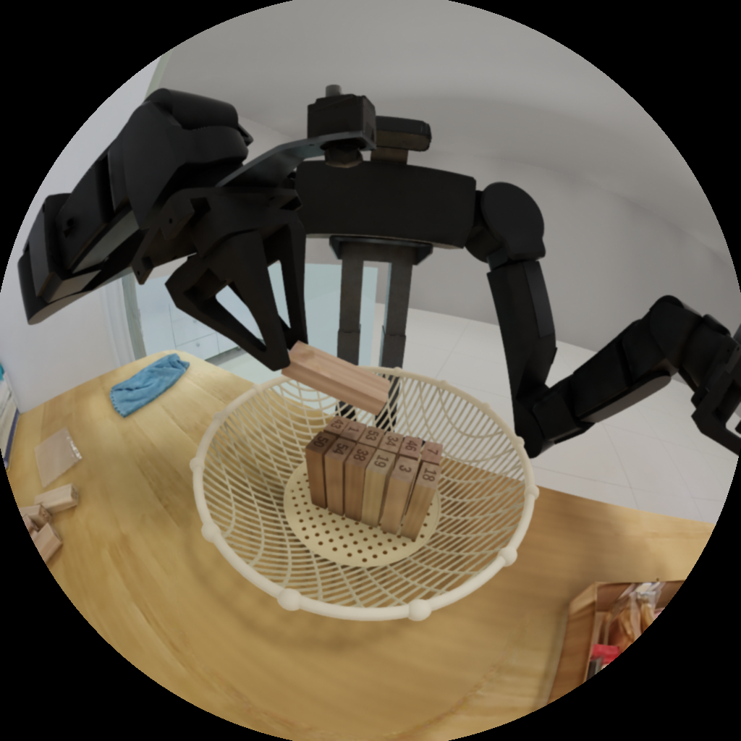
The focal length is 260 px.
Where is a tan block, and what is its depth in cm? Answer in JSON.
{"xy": [351, 391], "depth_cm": 15.3}
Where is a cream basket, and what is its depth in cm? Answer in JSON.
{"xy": [320, 532], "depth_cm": 17.1}
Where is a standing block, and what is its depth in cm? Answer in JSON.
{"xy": [417, 502], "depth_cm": 15.2}
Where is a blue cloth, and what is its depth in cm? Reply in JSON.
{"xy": [137, 398], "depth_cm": 28.4}
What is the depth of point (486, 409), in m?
0.223
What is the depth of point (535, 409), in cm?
36.1
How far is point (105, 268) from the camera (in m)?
0.200
